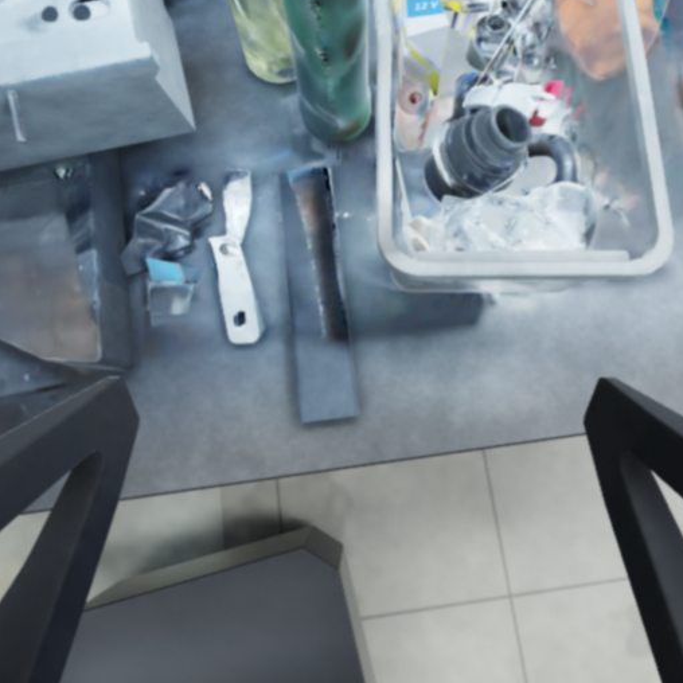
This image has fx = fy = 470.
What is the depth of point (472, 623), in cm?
115.4
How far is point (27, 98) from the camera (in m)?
0.30
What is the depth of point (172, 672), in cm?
92.1
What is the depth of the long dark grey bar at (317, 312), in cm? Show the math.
True span ≈ 22.7 cm
Edges: (301, 169), (329, 419)
Span in the image = √((329 - 301)² + (419 - 169)²) = 252 px
Distance = focal length · true span / span in the image = 470 · 22.7 / 252 = 42.3 cm
